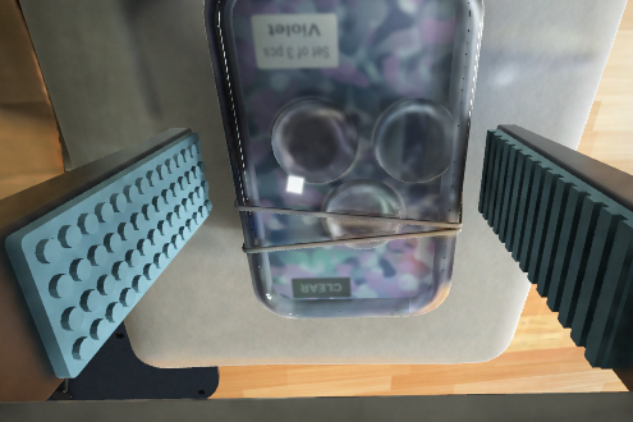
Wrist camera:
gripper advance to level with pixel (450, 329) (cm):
4.3
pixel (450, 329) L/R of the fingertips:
right
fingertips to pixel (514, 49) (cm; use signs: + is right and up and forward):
(5.4, 2.9, 3.0)
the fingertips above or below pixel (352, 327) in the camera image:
above
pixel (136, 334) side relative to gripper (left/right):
left
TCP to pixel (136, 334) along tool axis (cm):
4.5
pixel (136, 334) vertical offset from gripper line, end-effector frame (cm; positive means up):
-9.5
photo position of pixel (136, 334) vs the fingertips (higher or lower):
lower
